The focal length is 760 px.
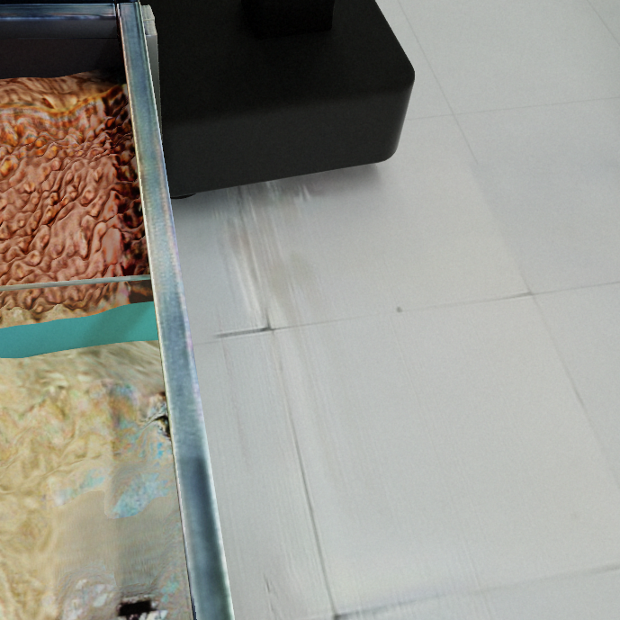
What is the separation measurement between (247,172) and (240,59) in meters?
0.241

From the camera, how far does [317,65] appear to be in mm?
1625

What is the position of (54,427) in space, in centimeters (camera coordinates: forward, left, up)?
(80.6, 27.5, -12.6)

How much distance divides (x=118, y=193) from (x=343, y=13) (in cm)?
106.7

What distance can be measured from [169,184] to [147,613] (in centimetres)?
109.1

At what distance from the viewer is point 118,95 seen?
959mm

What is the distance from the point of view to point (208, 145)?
1.578 m

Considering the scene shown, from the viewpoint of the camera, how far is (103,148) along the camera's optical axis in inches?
36.14

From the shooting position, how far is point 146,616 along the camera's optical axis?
72.0cm

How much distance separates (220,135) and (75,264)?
2.601 ft

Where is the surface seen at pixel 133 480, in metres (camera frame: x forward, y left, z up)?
(0.782, 0.183, -0.176)

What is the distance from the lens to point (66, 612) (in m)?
0.719

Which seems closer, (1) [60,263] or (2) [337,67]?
(1) [60,263]

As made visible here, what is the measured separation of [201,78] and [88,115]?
0.660m

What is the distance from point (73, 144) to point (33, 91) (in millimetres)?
93

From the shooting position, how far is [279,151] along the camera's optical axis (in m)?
1.658

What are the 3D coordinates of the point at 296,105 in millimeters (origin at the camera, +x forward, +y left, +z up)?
(1564, 29, 424)

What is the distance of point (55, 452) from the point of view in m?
0.802

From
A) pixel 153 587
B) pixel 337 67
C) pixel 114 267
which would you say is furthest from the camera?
pixel 337 67

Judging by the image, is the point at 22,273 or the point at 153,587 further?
the point at 22,273

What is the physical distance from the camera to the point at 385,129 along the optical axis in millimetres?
1700

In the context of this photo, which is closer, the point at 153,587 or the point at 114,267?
the point at 153,587

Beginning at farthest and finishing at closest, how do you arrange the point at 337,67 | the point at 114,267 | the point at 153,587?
the point at 337,67
the point at 114,267
the point at 153,587
